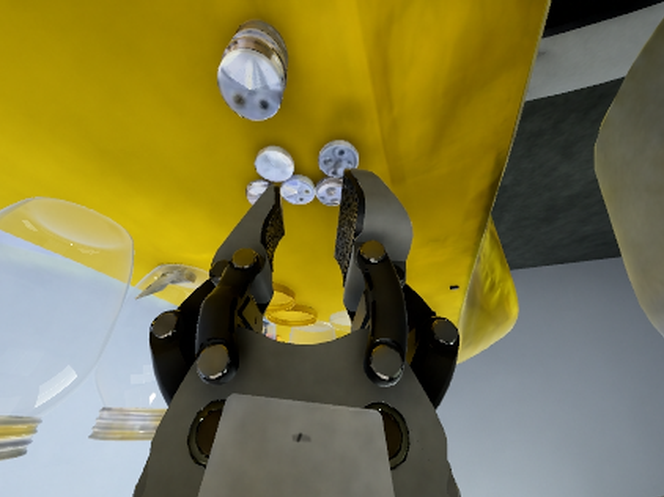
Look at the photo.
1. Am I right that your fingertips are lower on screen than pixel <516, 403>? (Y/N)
N.
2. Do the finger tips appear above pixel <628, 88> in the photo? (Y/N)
N.
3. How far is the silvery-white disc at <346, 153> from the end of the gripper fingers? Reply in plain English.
Something like 0.047 m.
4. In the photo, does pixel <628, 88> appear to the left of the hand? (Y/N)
N
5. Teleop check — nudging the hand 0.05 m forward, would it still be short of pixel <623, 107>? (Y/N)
Y
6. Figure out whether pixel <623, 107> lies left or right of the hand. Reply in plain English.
Hmm, right.
